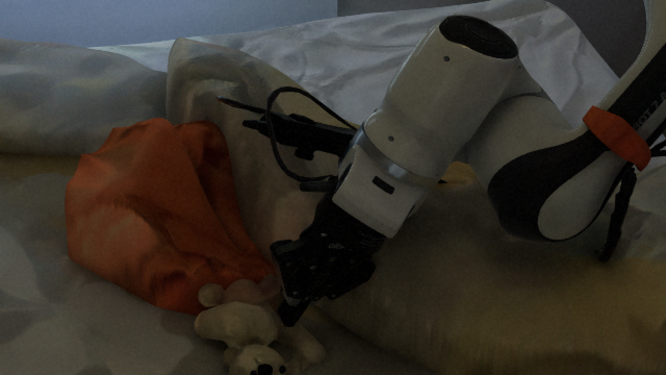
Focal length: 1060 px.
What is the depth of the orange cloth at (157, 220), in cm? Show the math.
True size ≈ 20.2 cm
Edge pixels: (68, 255), (235, 191)
Size in pixels = √((235 − 68)² + (255 − 191)²) = 179 px
Depth = focal length × true size ÷ size in pixels = 1060 × 20.2 ÷ 179 = 119.6 cm
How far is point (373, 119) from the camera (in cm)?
94.5
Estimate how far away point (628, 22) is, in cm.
229.8
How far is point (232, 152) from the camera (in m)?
1.217
